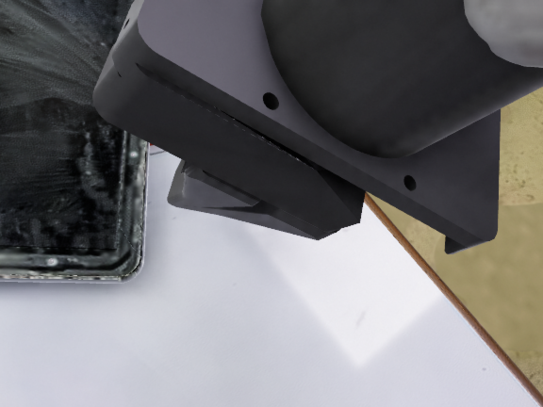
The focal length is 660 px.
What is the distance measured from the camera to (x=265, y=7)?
0.142 m

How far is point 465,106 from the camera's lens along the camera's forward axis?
12.9 cm

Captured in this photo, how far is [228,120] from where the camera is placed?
0.137 m

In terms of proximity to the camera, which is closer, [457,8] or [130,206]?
[457,8]

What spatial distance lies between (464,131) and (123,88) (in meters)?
0.089

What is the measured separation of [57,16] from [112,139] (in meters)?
0.060

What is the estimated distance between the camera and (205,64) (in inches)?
5.13

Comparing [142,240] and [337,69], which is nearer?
[337,69]

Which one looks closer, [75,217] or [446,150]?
[446,150]

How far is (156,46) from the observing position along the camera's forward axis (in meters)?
0.125

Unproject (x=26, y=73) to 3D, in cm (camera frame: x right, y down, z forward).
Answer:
(-9.5, -5.1, 26.0)

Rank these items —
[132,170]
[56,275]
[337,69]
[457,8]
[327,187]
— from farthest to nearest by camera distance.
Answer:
[132,170] → [56,275] → [327,187] → [337,69] → [457,8]

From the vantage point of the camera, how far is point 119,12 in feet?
0.913

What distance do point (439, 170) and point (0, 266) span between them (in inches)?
6.11

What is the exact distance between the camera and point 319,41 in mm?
130

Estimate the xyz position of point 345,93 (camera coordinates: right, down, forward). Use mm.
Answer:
(15, -22, 133)

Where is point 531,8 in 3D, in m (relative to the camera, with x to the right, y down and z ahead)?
(0.040, -0.030, 0.100)

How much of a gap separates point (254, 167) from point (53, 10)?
0.161 metres

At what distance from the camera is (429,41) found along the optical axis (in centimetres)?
11.6

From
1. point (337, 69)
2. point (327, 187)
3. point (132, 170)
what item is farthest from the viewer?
point (132, 170)

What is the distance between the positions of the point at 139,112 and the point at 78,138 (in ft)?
0.398

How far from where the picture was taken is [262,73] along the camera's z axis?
0.138 meters
